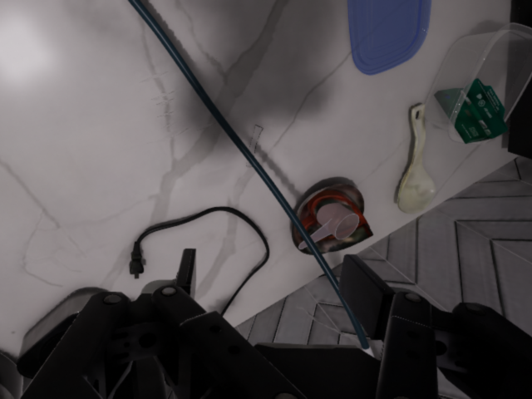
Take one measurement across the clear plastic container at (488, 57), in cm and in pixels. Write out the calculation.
Actual size ≈ 12.2 cm
Edges: (444, 59), (519, 99)
Size in the image = sqrt((519 - 444)^2 + (99 - 59)^2) = 85 px
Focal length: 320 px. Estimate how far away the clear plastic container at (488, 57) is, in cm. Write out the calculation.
Distance from the camera = focal length * actual size / size in the image = 320 * 12.2 / 85 = 45.9 cm
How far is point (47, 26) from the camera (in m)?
0.30
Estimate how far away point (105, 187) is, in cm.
39.4
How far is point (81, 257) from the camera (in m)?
0.43
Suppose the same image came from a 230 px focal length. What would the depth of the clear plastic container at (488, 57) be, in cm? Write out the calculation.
Distance from the camera = focal length * actual size / size in the image = 230 * 12.2 / 85 = 33.0 cm
